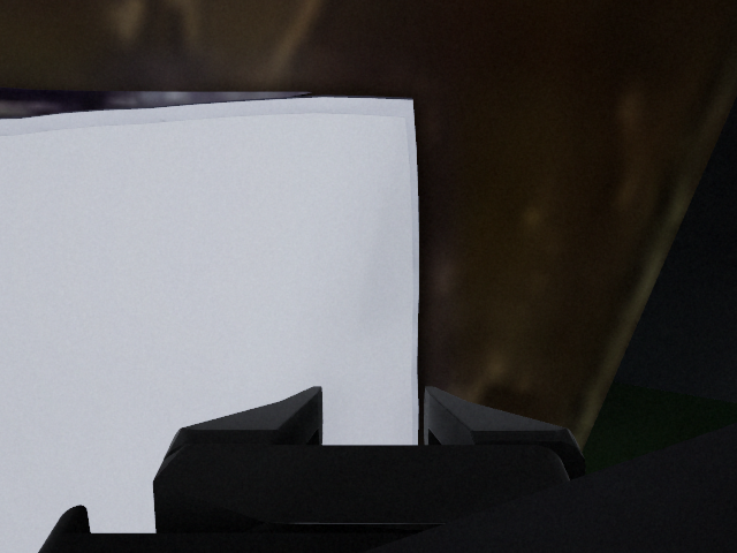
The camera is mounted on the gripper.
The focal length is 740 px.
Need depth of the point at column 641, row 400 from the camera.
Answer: Approximately 1210 mm
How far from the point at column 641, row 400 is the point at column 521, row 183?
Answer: Approximately 1084 mm
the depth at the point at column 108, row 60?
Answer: Approximately 220 mm
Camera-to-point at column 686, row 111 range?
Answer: Approximately 222 mm
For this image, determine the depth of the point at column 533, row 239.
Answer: Approximately 236 mm
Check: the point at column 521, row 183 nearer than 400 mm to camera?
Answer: Yes
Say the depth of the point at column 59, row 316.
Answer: Approximately 240 mm
